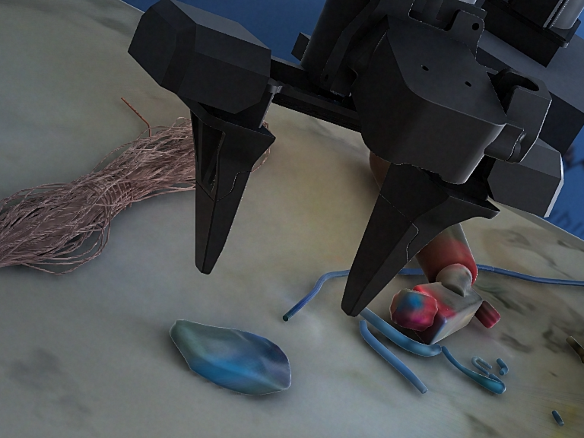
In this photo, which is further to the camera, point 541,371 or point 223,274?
point 541,371

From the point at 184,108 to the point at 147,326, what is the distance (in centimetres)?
22.0

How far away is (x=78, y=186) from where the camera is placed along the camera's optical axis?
0.877 m

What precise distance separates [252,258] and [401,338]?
8.1 centimetres

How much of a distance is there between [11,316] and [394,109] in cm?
18.6

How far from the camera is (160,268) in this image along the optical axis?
2.867ft

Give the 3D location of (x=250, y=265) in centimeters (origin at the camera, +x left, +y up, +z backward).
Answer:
(2.0, -2.2, -91.7)

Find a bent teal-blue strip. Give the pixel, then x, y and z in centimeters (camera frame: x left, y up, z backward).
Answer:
[498, 386], at (-10.0, -8.1, -92.6)

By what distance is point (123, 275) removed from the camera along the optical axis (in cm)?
85.3

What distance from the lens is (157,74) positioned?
0.746 m

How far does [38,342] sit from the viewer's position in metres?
0.779

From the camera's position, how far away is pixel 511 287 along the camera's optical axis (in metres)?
1.038

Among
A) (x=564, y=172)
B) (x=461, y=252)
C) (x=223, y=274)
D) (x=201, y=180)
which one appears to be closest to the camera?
(x=201, y=180)

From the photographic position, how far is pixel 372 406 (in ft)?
2.838

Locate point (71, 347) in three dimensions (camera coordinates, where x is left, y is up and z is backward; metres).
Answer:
(0.091, -0.053, -0.787)

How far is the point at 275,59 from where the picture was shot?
30.56 inches

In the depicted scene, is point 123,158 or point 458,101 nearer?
point 458,101

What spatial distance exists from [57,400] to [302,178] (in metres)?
0.301
